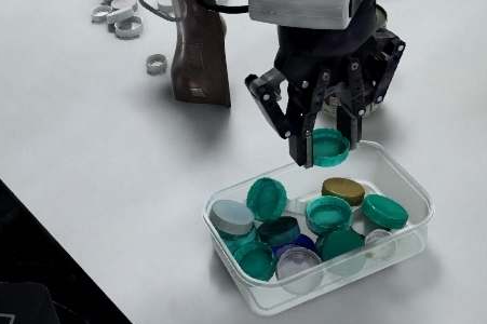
Prompt: How wide is the white cap at (240, 223) from the gripper's point of view?
A. 0.080 m
B. 0.019 m
C. 0.038 m
Response: C.

Prompt: Not the pixel distance, the real one: how far is the green disc at (323, 138) from the golden cap at (337, 189)?
A. 0.007 m
B. 0.058 m
C. 0.014 m
D. 0.029 m
Response: B.

Prompt: Give the depth of the white cap at (240, 223) relative to the camera.
A. 0.601 m
B. 0.364 m
Response: A.

Prompt: Camera-to-golden cap at (337, 189) range?
A. 0.409 m
B. 0.647 m
Response: B.

